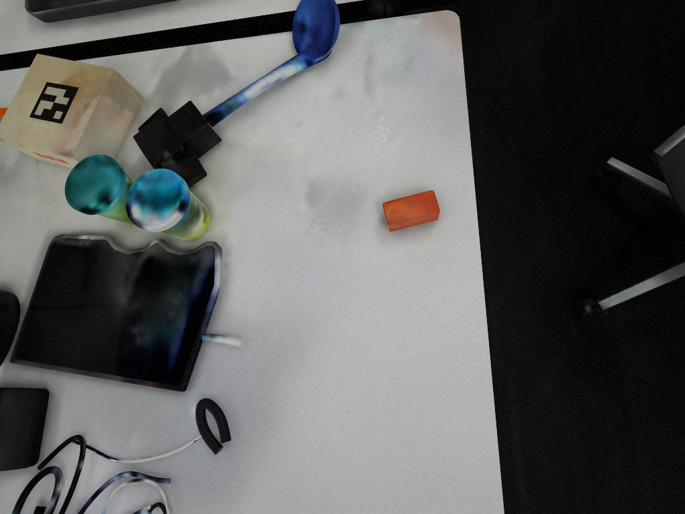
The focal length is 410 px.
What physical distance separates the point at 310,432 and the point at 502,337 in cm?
84.0

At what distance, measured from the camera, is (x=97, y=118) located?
0.522m

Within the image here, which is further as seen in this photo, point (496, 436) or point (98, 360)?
point (98, 360)

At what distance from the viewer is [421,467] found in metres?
0.405

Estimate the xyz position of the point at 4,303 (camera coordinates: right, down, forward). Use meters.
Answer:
(-0.428, 0.059, 0.513)

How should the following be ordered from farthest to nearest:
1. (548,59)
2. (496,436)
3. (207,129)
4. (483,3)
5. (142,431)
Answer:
1. (483,3)
2. (548,59)
3. (207,129)
4. (142,431)
5. (496,436)

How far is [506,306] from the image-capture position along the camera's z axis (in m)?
1.141

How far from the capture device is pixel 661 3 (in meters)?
1.292

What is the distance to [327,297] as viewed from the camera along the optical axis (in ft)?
1.525

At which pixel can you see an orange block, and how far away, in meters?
(416, 208), 0.444 meters

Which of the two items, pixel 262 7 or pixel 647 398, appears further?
pixel 647 398

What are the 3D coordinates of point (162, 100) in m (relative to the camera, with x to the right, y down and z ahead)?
(-0.256, -0.222, 0.577)

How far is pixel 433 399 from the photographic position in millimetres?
419

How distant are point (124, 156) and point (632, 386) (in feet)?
4.080

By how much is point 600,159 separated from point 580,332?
1.693 feet

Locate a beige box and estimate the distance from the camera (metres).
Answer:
[65, 120], 0.518 metres

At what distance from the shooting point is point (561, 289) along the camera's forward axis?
112.8 cm

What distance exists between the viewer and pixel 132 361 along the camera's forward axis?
1.560 feet

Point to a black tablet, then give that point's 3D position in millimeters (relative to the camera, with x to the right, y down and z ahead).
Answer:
[152, 288], at (-231, 38, 495)

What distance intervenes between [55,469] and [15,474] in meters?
0.067
